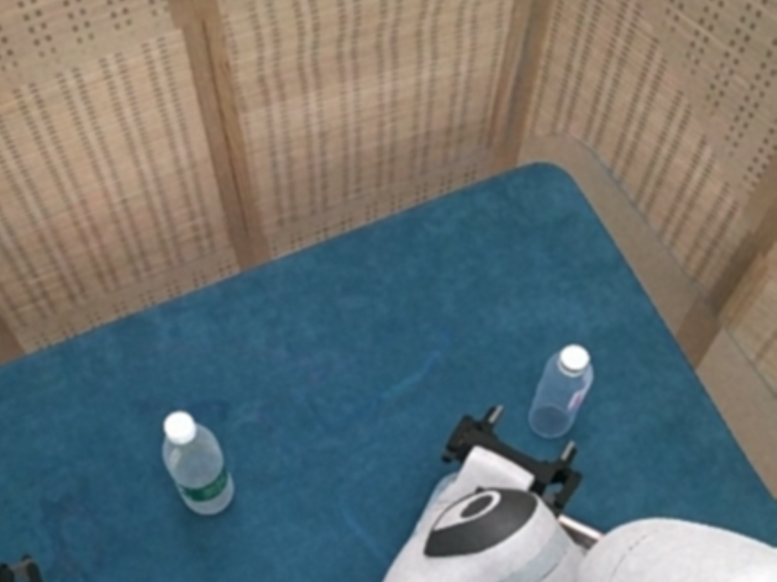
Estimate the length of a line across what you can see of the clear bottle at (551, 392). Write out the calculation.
True size ≈ 5.3 cm
Endpoints: (537, 386), (578, 405)
Size in pixels = √((578 - 537)² + (405 - 386)²) = 45 px
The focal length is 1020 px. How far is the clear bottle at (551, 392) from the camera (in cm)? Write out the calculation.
Distance = focal length · true size / size in pixels = 1020 · 5.3 / 45 = 120.1 cm
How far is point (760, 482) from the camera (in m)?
1.282
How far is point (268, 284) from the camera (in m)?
1.418
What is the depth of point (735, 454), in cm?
129.7
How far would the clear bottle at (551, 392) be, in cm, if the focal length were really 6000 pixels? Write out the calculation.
Distance = focal length · true size / size in pixels = 6000 · 5.3 / 45 = 706.7 cm
